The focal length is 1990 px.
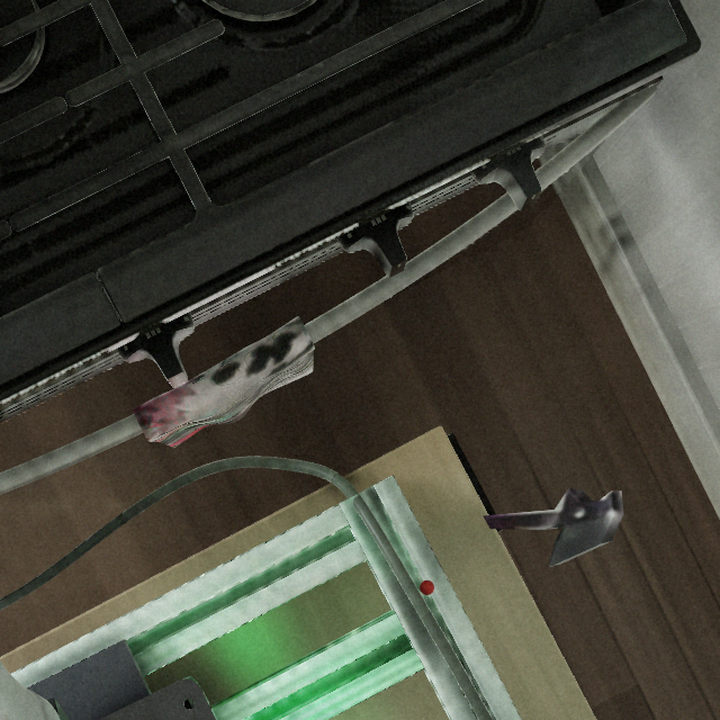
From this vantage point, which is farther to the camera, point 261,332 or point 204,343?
point 261,332

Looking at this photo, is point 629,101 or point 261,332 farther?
point 261,332

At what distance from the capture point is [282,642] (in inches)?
48.28

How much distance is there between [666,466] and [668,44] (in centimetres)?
98.0

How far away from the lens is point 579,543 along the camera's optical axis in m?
1.204

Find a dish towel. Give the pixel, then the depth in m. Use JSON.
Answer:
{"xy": [253, 378], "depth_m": 1.313}

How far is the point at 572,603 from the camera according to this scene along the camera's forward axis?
2.083 metres

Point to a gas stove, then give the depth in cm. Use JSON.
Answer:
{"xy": [567, 77], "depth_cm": 116.7}

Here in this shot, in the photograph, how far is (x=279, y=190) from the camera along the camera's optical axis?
1155 mm

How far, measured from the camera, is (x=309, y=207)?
1.158 meters

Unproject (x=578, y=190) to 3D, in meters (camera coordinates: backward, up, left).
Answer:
(-2.001, 0.171, -0.220)

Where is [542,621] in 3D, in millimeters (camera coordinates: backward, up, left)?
(-1232, -162, -113)

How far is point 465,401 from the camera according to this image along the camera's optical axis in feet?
6.873

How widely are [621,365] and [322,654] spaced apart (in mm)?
976

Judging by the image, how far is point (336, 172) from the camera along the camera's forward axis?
1157mm

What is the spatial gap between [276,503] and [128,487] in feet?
0.508

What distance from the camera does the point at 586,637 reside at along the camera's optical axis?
2.081 metres

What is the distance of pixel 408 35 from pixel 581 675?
1.071 meters

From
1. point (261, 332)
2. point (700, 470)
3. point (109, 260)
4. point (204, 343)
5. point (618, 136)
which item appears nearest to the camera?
point (109, 260)
